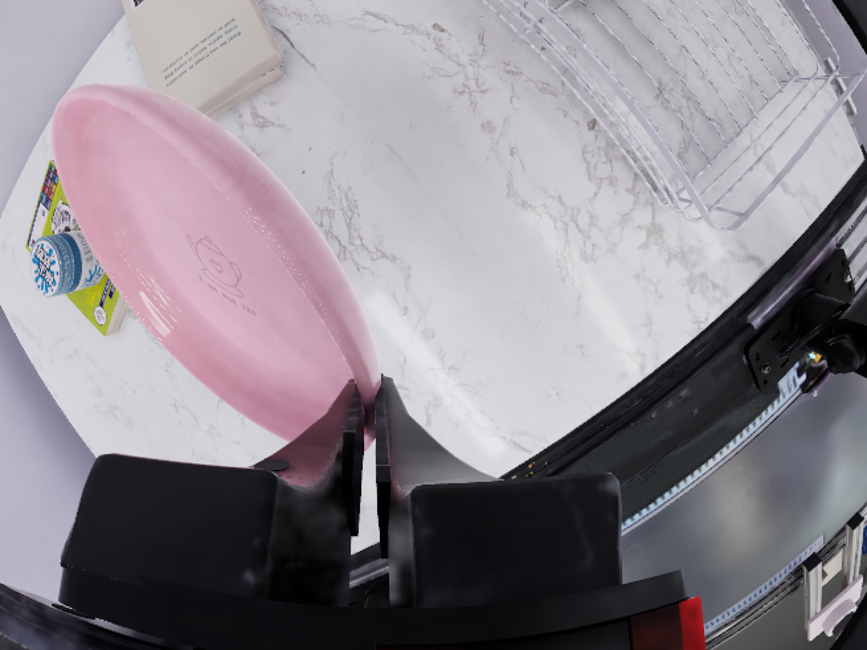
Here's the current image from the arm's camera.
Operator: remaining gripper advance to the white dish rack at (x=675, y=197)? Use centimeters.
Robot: around 15.0 centimeters
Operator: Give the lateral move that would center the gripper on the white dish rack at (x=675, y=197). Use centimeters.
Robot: 21.8 centimeters right
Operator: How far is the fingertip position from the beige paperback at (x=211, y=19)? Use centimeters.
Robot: around 37.8 centimeters
